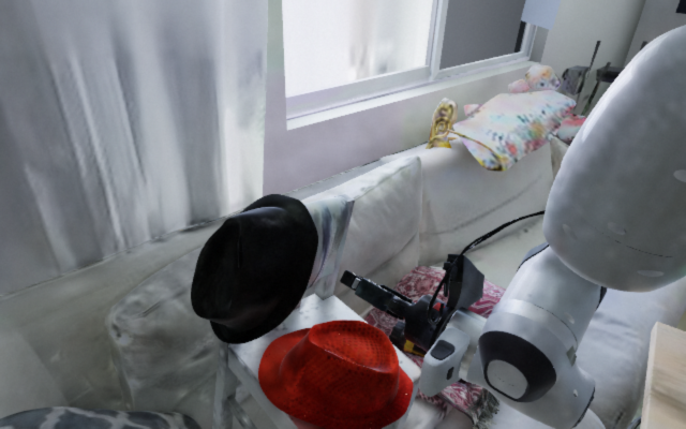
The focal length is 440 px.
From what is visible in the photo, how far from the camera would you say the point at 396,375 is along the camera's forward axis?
28.05 inches

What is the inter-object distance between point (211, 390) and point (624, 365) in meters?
1.060

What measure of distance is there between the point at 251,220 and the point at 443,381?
36.4 centimetres

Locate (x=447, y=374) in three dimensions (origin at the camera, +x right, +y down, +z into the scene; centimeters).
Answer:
(13.3, 20.4, 56.5)

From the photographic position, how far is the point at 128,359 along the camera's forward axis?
0.824 meters

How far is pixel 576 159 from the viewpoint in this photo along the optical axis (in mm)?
286

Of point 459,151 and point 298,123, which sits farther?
point 459,151

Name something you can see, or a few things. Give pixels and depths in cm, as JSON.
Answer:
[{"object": "black hat", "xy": [241, 302], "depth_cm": 68.1}, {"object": "colorful patterned fabric", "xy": [524, 133], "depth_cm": 150.1}, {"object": "red hat", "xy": [300, 376], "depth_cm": 69.9}]

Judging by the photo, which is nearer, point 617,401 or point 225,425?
point 225,425

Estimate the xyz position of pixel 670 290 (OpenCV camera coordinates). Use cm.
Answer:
(104.4, 24.1, 141.7)

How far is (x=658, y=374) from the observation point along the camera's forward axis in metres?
0.714

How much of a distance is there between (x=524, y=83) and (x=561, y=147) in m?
0.325

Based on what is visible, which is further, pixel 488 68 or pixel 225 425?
pixel 488 68

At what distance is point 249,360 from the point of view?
2.541 feet

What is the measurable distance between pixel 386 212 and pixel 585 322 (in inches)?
29.19

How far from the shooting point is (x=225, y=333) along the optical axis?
780mm

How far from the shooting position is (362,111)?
1.455 m

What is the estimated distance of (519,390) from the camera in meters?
0.486
